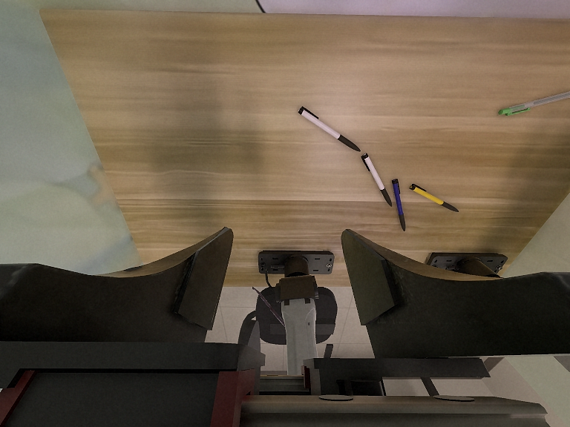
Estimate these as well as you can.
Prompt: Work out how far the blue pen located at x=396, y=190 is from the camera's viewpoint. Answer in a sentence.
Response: It's about 417 mm away.

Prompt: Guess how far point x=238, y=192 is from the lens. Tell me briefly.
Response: 427 mm from the camera.

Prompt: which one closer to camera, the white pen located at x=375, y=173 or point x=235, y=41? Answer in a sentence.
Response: Point x=235, y=41 is in front.

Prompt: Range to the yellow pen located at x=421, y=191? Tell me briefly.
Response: Depth: 420 mm.

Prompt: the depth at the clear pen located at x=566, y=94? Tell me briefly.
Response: 336 mm.

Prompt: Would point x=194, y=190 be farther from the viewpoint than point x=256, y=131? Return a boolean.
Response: True

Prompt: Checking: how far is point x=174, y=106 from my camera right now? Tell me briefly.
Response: 348 mm from the camera.

